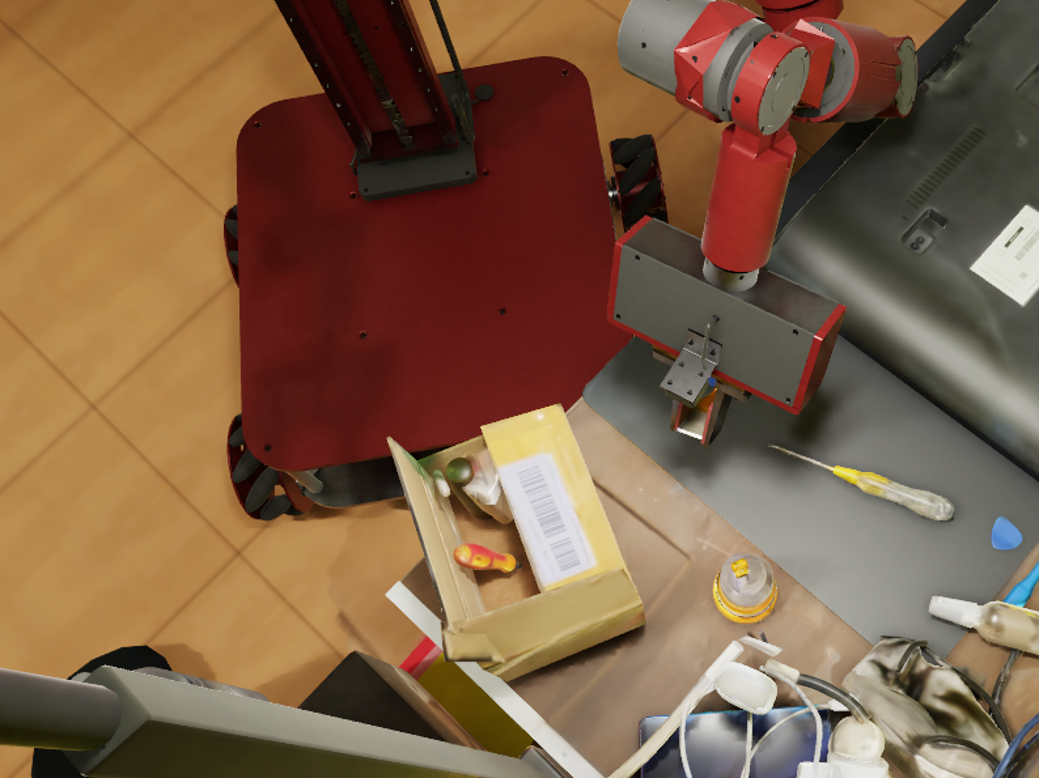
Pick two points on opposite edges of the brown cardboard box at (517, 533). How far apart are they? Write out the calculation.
Actual size: about 20.3 cm
Edges: (489, 423), (551, 662)
Apparent size = sqrt((551 - 489)^2 + (662 - 423)^2) = 247 px
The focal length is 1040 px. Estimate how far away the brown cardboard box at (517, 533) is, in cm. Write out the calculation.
Depth = focal length * actual size / apparent size = 1040 * 20.3 / 247 = 85.5 cm
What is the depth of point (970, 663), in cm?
88.4
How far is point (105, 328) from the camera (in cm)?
185.8
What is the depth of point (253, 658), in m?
1.64
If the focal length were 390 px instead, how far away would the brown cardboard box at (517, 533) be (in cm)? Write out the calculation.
Depth = focal length * actual size / apparent size = 390 * 20.3 / 247 = 32.1 cm
